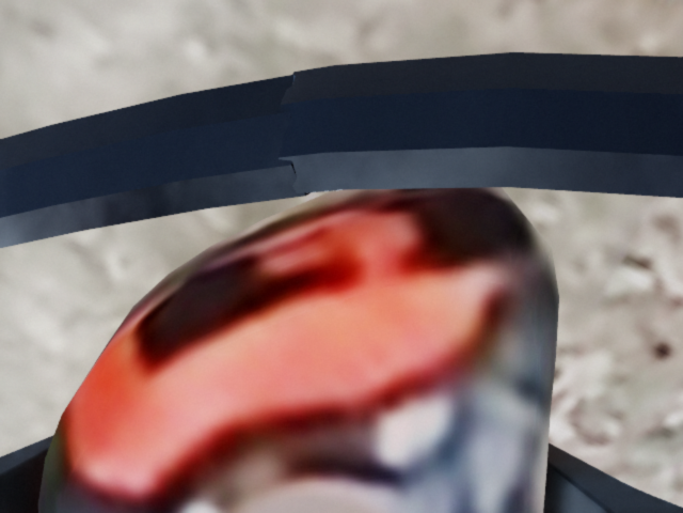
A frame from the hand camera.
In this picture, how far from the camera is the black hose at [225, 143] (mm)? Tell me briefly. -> Somewhere near 82 mm.
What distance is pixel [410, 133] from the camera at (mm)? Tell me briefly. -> Around 76 mm.
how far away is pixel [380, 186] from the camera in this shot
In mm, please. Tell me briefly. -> Depth: 81 mm.
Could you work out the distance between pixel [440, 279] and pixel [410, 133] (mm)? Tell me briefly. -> Around 18 mm, point to point.
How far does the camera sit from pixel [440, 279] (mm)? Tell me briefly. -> About 85 mm from the camera.
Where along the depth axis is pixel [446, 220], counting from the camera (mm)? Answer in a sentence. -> It's about 89 mm away.
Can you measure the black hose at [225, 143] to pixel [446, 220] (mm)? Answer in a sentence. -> That's roughly 28 mm.
